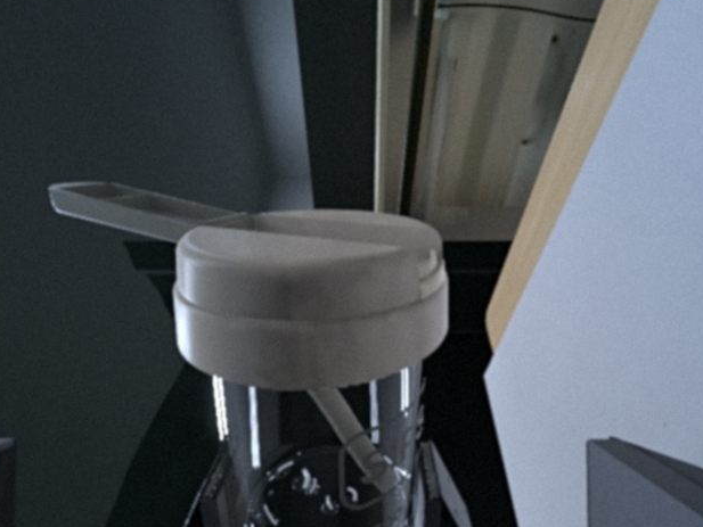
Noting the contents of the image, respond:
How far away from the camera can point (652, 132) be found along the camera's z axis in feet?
0.773

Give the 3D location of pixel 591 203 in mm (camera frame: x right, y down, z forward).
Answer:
(192, -48, 299)

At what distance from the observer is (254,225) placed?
145 mm

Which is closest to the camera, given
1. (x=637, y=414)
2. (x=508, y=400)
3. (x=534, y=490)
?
(x=637, y=414)

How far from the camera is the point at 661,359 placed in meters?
0.224

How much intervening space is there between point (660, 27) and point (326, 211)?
248 mm

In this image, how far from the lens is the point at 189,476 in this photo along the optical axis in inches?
51.96

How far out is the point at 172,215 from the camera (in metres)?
0.157

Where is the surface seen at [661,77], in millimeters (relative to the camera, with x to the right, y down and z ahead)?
(189, -113, 229)

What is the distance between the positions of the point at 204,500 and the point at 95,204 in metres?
0.111

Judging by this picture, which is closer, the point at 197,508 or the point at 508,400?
the point at 197,508

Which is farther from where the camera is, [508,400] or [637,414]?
[508,400]

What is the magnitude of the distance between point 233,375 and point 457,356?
5.852 ft

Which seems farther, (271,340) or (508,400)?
(508,400)

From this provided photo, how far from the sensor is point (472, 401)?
1.524 m

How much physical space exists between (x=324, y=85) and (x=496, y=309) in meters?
1.072

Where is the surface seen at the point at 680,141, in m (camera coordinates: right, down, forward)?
(0.189, -0.070, 0.213)

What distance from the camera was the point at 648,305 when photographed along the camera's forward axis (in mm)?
236

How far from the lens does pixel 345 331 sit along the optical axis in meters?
0.086

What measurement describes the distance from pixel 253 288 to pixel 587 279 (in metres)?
0.306

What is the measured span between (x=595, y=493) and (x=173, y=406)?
174.7 cm

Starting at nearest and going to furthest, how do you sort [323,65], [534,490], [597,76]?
[597,76], [534,490], [323,65]

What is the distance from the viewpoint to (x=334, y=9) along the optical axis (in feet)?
3.968
